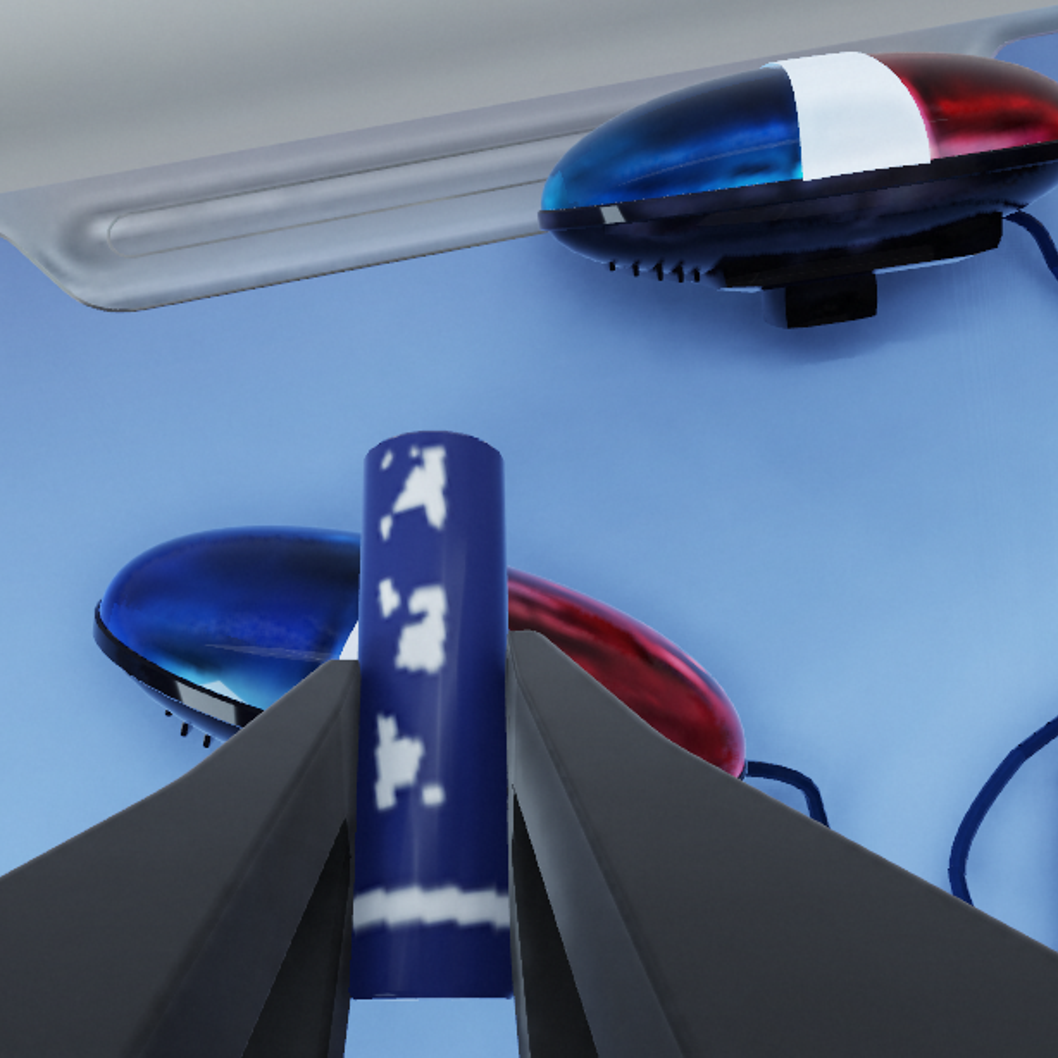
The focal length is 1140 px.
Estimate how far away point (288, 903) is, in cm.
6.6
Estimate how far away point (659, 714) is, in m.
0.172
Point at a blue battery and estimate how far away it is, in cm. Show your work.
Location: (431, 714)
Opposite edges: (430, 430), (430, 1001)
Span in the image = 1001 - 430 = 571 px
Real span ≈ 4.9 cm
Depth = focal length * real span / span in the image = 1140 * 4.9 / 571 = 9.8 cm
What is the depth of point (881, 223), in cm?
21.2
